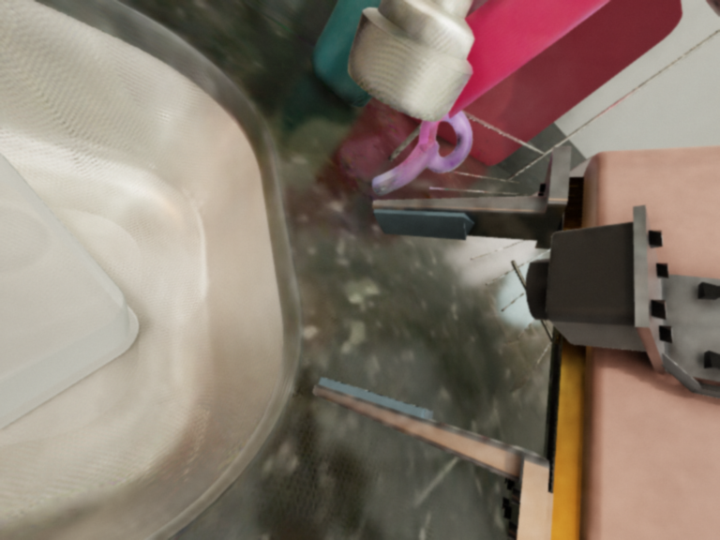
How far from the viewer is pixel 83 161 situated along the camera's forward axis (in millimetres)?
272

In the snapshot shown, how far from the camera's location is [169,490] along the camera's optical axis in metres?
0.158

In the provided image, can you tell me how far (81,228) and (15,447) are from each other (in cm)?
16.3

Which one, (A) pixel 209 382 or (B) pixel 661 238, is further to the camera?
(A) pixel 209 382

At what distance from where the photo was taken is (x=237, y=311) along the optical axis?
238mm

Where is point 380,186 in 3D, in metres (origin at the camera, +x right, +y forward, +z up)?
(0.017, 0.267, 0.072)

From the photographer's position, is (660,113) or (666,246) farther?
(660,113)

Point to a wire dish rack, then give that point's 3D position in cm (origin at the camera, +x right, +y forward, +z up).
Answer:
(681, 58), at (47.8, 46.3, 31.4)

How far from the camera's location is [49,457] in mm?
193

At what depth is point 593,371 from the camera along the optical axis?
87mm

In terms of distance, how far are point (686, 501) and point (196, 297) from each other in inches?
12.08

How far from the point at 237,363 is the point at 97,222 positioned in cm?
18.4

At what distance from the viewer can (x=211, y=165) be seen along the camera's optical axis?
0.910 ft

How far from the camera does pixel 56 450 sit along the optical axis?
197mm

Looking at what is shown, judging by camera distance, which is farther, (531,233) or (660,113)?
(660,113)

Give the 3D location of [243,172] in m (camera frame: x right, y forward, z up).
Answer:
(-0.096, 0.257, 0.080)

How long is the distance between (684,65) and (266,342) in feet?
2.773

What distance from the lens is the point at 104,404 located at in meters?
0.221
